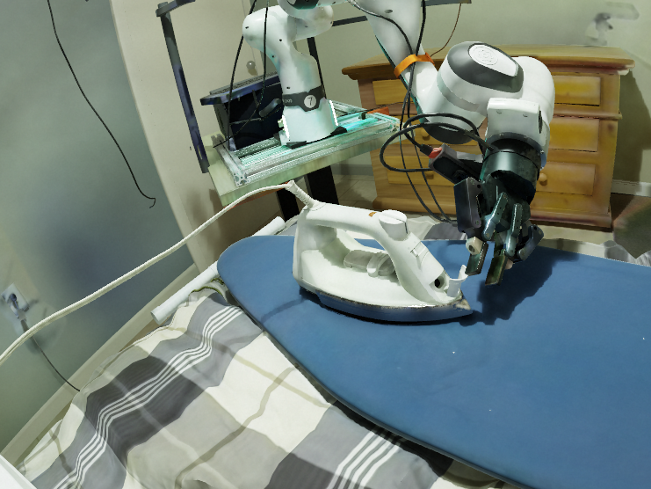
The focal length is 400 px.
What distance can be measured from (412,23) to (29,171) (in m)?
1.543

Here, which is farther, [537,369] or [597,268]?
[597,268]

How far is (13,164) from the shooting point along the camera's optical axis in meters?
1.269

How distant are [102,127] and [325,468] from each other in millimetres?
1749

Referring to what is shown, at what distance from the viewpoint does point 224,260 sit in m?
0.723

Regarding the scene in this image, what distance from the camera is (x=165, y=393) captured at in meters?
0.490

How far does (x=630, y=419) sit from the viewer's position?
0.889ft

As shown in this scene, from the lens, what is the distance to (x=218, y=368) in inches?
20.92

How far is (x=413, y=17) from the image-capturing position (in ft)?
1.897

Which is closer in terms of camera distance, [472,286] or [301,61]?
[472,286]

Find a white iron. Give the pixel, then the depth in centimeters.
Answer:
[385, 294], 48.0 centimeters

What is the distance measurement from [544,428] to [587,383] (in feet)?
0.233

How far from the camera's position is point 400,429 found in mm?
362

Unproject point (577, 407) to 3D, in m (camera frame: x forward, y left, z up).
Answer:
(0.306, -0.232, -0.157)

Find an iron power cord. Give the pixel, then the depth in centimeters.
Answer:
(11, 349), 29.5 centimeters

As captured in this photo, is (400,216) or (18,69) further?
(18,69)

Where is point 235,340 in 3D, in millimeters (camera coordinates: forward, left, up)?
(551, 129, -133)

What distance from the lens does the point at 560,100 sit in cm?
145.3

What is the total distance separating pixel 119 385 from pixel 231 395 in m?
0.182
